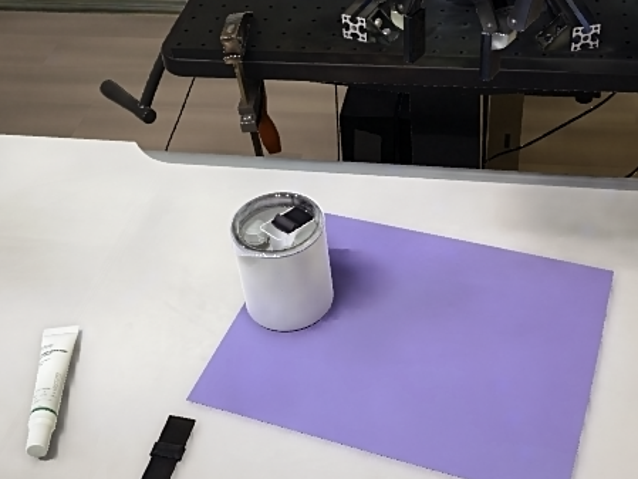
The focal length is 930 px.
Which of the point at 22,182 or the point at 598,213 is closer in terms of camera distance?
the point at 598,213

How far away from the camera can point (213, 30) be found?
1.10 metres

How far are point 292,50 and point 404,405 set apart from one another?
0.45 metres

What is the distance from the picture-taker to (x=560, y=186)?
3.250 feet

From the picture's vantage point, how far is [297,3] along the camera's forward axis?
1132 millimetres

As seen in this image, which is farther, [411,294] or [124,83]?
[124,83]

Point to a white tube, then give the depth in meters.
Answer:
(49,397), 0.826 meters

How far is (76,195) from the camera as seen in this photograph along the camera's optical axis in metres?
1.06

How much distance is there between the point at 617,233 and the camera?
0.93 metres

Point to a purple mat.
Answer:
(516, 371)

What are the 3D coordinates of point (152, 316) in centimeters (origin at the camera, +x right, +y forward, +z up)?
(-16.0, 91.3, -7.3)

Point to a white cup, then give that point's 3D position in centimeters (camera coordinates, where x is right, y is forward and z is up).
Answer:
[286,307], at (-2.9, 85.2, -6.1)

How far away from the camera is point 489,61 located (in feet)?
2.14

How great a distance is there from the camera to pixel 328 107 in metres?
2.37

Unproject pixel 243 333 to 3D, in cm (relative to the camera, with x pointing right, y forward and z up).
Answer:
(-7.0, 88.2, -8.7)

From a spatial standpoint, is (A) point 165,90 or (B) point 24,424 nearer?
(B) point 24,424

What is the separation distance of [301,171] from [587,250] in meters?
0.33

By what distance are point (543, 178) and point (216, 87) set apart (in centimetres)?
159.8

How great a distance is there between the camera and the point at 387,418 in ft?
2.61

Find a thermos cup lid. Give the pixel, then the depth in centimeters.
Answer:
(265,218), 85.5 centimeters

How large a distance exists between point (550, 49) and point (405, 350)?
389 millimetres
